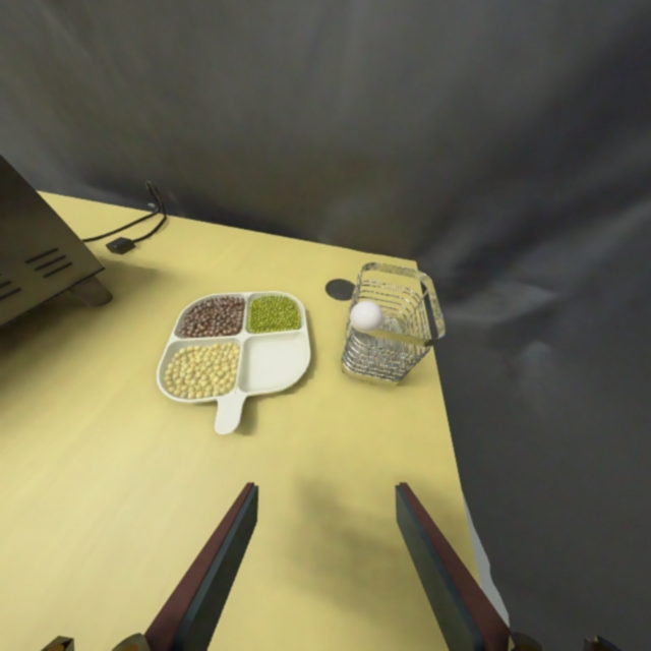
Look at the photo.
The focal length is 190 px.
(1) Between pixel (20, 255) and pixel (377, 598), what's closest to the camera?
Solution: pixel (377, 598)
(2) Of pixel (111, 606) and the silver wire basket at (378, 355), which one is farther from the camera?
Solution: silver wire basket at (378, 355)
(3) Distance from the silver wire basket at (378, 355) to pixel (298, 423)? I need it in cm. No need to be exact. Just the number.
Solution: 13
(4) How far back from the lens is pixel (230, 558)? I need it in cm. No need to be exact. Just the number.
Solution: 8
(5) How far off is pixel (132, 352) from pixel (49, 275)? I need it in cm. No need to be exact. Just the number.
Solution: 12
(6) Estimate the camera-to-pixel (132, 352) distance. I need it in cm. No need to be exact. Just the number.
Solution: 23
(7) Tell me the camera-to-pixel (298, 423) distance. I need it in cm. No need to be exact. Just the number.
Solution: 20
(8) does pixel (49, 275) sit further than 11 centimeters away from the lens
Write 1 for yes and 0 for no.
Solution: 1
